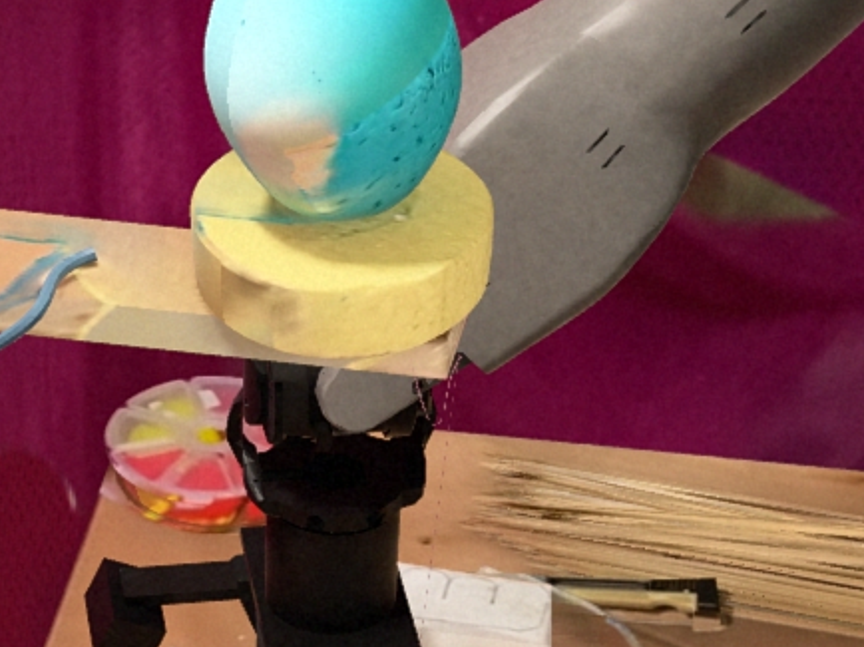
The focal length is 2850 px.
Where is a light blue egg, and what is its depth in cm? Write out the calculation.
Position in the image: (349, 134)
Opposite edges: (205, 66), (461, 66)
Span in the image = 461 - 205 = 256 px
Real span ≈ 8.3 cm
Depth = focal length * real span / span in the image = 2850 * 8.3 / 256 = 92.4 cm
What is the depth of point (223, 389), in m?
1.511
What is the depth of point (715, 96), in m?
1.118
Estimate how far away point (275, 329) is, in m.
0.949
